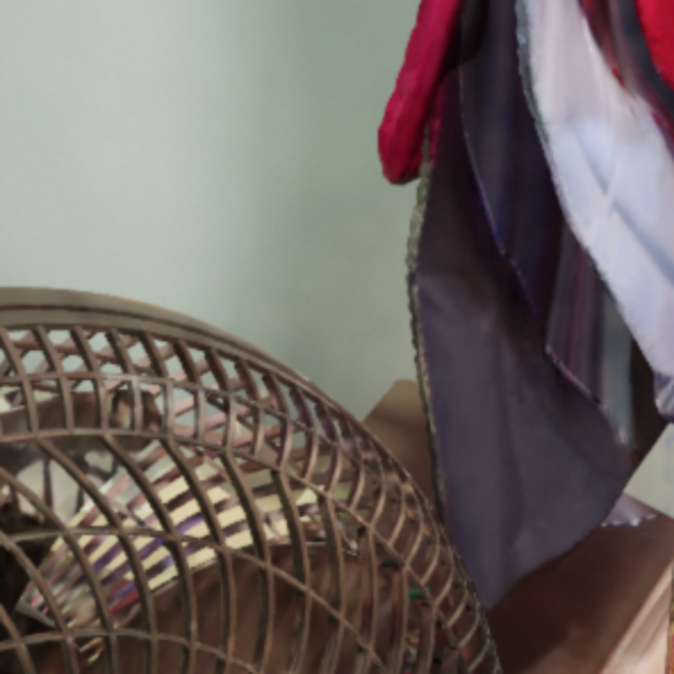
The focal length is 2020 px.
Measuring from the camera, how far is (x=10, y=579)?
23.83 inches

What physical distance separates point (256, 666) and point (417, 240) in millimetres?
169

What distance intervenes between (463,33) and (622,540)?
32.6 centimetres

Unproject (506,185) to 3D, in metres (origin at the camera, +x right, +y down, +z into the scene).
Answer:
(0.057, -0.051, 0.674)

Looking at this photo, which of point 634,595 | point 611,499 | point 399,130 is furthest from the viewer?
point 634,595

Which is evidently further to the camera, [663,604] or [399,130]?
[663,604]

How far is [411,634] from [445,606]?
0.18 m

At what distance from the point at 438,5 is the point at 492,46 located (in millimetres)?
41

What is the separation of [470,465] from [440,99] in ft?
0.44

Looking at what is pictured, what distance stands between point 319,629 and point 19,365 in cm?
16.1

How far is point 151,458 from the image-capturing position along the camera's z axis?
661 mm

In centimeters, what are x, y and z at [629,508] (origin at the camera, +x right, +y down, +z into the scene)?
(13.2, 7.8, 91.0)

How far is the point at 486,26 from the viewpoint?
2.122 feet

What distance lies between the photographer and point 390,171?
0.67 meters

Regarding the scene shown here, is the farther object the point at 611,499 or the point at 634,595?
the point at 634,595

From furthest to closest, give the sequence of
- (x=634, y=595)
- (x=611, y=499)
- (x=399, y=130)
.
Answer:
(x=634, y=595) → (x=611, y=499) → (x=399, y=130)

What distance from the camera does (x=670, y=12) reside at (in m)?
0.60

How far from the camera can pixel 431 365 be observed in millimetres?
685

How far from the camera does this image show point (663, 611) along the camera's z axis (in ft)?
2.84

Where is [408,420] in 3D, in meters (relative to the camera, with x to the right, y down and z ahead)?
(0.033, 0.038, 0.933)

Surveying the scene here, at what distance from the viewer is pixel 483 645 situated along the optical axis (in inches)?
24.57

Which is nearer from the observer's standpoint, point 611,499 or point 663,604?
point 611,499

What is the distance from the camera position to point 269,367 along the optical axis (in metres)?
0.59
